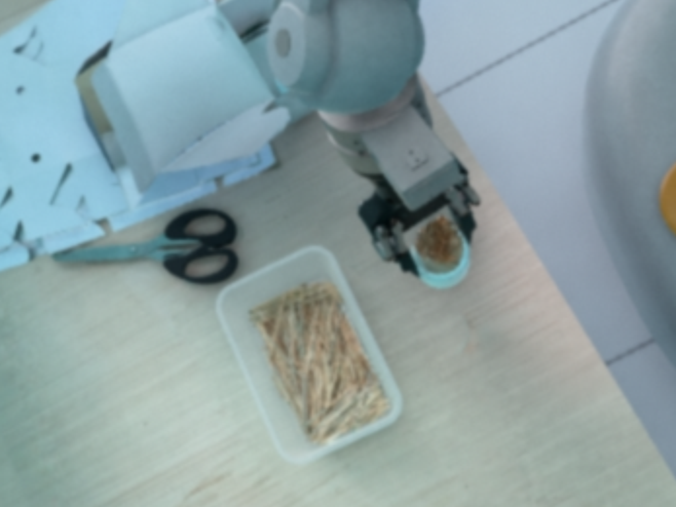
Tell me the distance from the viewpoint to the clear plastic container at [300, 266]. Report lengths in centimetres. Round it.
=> 97
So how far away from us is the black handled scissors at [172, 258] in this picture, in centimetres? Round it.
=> 102
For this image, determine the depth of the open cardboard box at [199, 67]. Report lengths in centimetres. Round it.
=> 98
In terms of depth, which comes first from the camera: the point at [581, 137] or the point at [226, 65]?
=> point at [226, 65]
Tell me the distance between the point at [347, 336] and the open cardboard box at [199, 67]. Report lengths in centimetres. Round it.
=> 30
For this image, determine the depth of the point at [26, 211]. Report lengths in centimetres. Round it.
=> 106
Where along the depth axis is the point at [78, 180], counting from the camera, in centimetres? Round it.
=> 106
